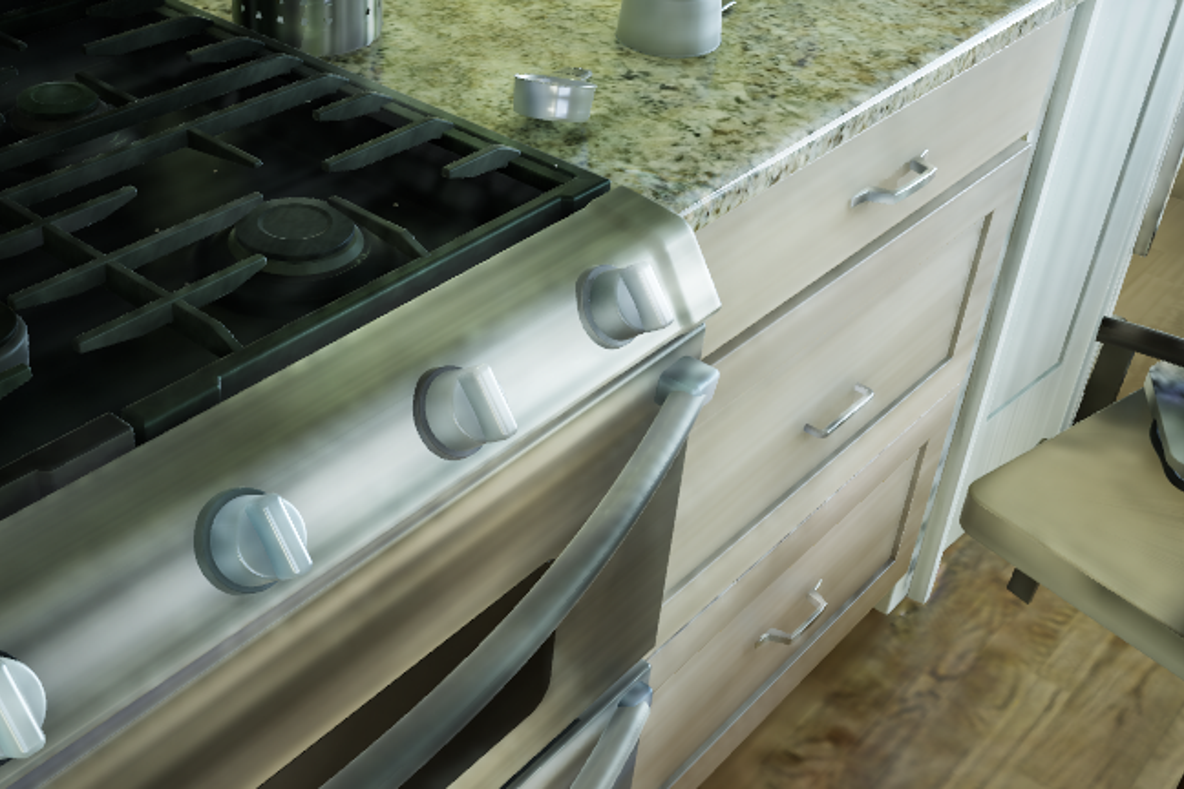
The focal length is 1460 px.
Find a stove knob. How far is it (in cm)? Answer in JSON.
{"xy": [465, 417], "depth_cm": 74.4}
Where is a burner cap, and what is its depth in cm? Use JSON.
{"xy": [48, 97], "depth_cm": 103.7}
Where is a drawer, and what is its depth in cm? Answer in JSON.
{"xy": [814, 563], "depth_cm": 157.1}
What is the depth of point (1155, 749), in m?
1.798
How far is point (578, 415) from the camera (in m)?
0.855
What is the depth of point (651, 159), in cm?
101.3
